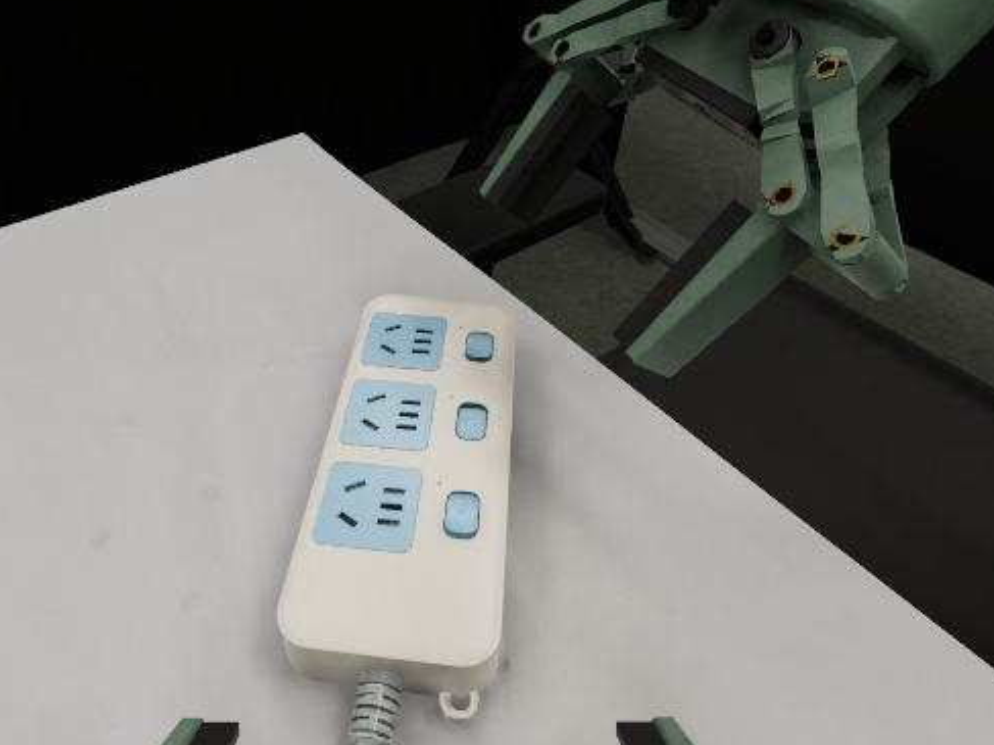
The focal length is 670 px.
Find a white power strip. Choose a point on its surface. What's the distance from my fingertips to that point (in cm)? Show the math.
Where the fingertips would meet: at (428, 727), depth ~ 15.1 cm
White power strip: at (409, 403), depth ~ 26.7 cm
Forward = object depth - fingertip depth = 26.7 - 15.1 = 11.6 cm
Right of the fingertips ~ -0.9 cm
Down from the fingertips ~ -6.6 cm
Distance = sqrt(forward**2 + right**2 + down**2) = sqrt(11.6**2 + (-0.9)**2 + (-6.6)**2) = 13.4 cm
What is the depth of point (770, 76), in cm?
17.5
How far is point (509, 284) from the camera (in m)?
1.375
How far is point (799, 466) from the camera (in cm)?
52.4
